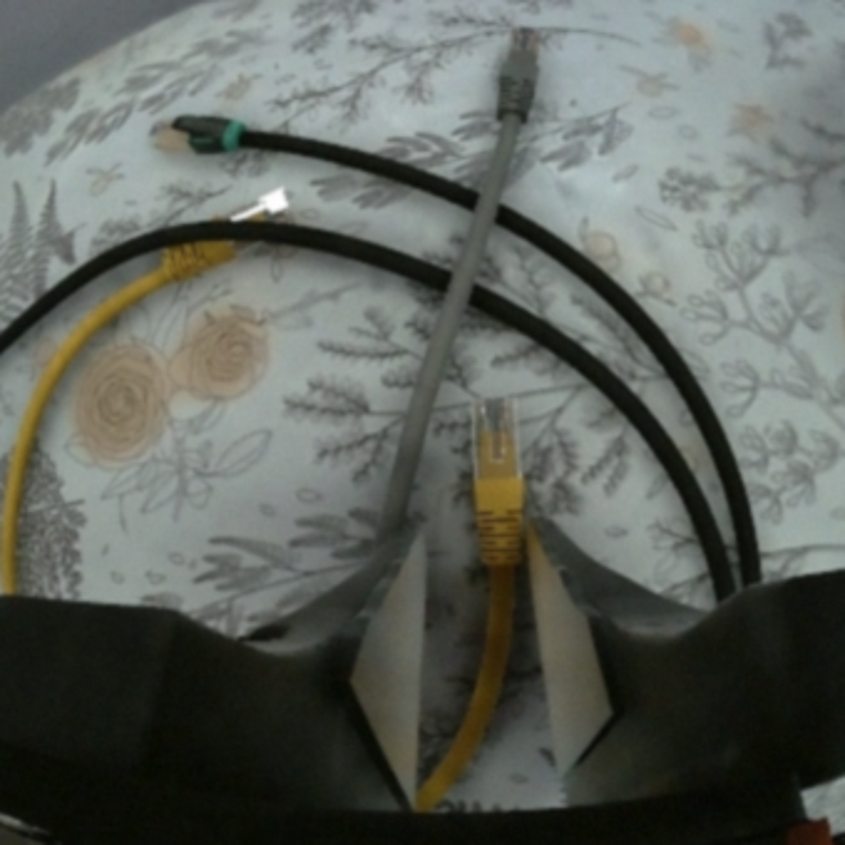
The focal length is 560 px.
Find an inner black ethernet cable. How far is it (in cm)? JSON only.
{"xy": [287, 232], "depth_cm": 14.3}
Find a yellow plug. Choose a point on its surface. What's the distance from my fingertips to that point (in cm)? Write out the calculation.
Where the fingertips would meet: pixel (474, 504), depth ≈ 14.1 cm
Yellow plug: pixel (493, 503), depth ≈ 14.3 cm
Forward = object depth - fingertip depth = 14.3 - 14.1 = 0.2 cm
Right of the fingertips ≈ 0.5 cm
Down from the fingertips ≈ 0.0 cm
Straight-line distance = √(forward² + right² + down²) = √(0.2² + 0.5² + 0.0²) = 0.5 cm
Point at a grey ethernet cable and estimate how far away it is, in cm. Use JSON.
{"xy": [448, 326], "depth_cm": 13.8}
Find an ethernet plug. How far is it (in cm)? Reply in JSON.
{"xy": [170, 137], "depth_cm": 15.5}
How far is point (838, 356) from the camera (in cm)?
15.6
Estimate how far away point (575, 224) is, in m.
0.159
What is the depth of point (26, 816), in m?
0.021
